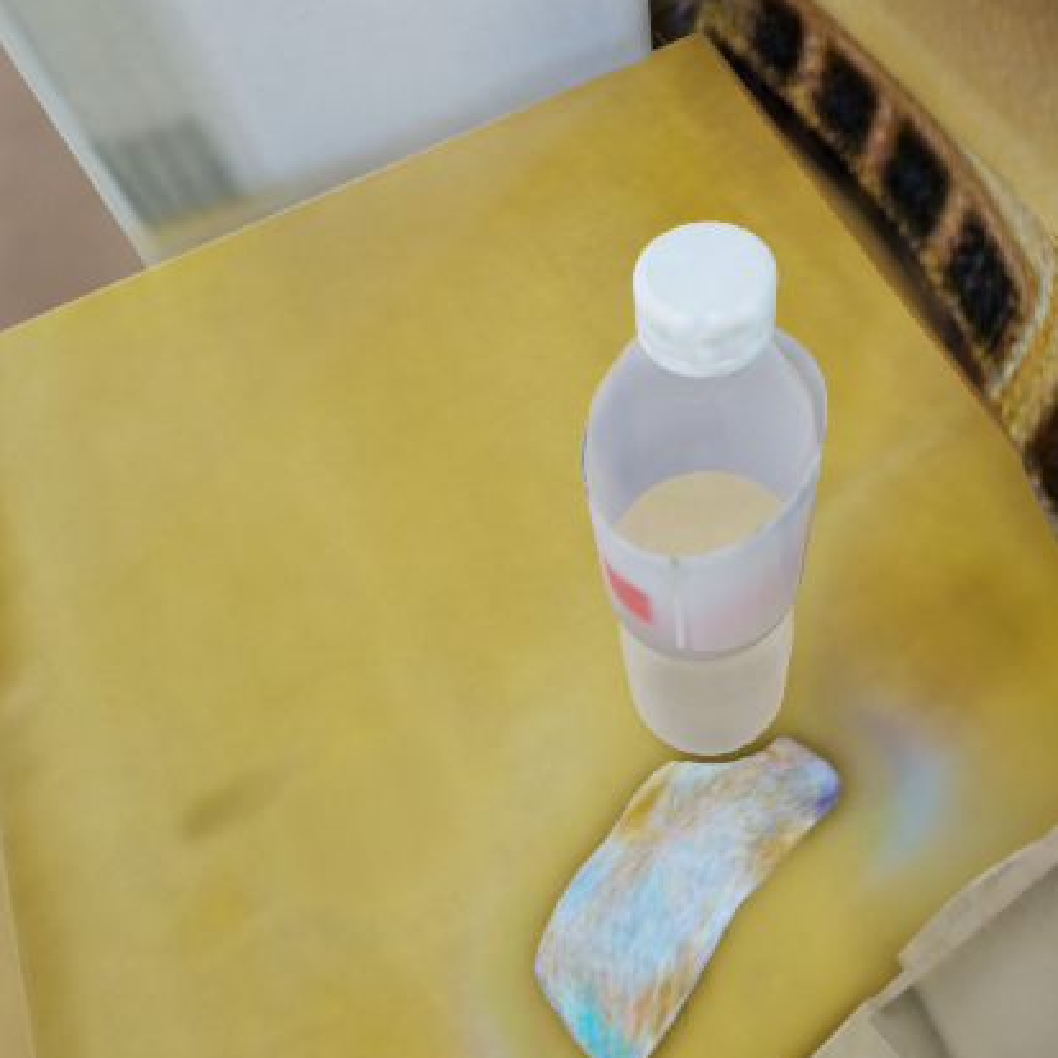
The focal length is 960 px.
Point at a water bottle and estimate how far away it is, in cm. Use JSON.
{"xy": [721, 485], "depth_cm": 22.9}
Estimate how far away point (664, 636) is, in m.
0.294
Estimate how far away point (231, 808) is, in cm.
40.2
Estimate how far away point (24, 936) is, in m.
0.385
